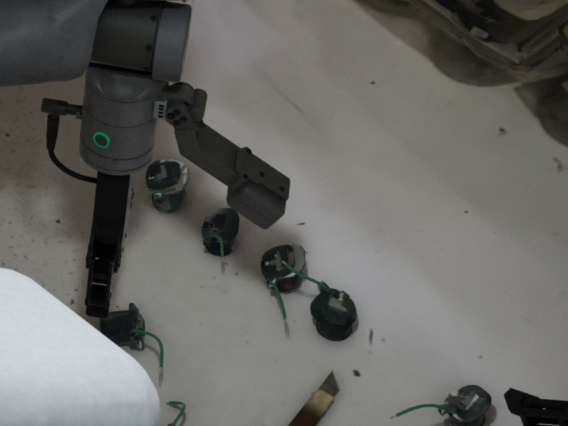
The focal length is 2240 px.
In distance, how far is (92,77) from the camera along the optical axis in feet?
5.381

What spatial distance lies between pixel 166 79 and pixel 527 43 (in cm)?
46.2

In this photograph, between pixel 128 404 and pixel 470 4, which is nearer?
pixel 128 404

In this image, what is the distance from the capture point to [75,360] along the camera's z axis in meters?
1.074

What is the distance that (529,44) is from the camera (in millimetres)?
1977

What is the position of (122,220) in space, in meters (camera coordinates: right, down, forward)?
(-0.125, 0.006, 1.728)

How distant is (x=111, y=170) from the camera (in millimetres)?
1685

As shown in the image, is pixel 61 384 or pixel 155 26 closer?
pixel 61 384

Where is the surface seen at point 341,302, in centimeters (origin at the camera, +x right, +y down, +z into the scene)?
(4.8, 7.3, 183.6)

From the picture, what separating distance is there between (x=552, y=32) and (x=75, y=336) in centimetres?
98.8

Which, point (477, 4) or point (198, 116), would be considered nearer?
point (198, 116)

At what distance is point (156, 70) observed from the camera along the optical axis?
161.3 cm

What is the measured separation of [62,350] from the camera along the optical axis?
3.529 feet

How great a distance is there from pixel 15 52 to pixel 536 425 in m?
0.457

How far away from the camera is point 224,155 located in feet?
5.555

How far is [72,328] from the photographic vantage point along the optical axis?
1112 millimetres

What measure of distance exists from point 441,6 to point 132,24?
50.3 cm

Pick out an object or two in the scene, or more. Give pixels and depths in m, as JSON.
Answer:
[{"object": "dark flanged cylinder", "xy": [131, 330], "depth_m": 1.826}]
